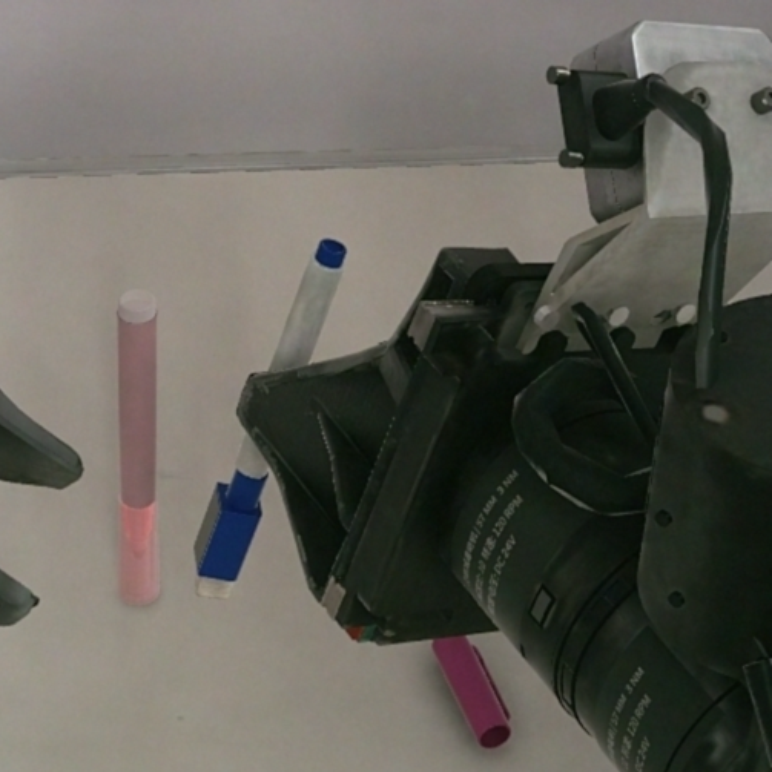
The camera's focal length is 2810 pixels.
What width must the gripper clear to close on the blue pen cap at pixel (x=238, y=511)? about 1.5 centimeters
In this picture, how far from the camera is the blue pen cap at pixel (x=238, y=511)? about 75.0 centimeters
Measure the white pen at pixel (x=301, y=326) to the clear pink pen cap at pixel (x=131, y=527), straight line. about 17.6 centimeters
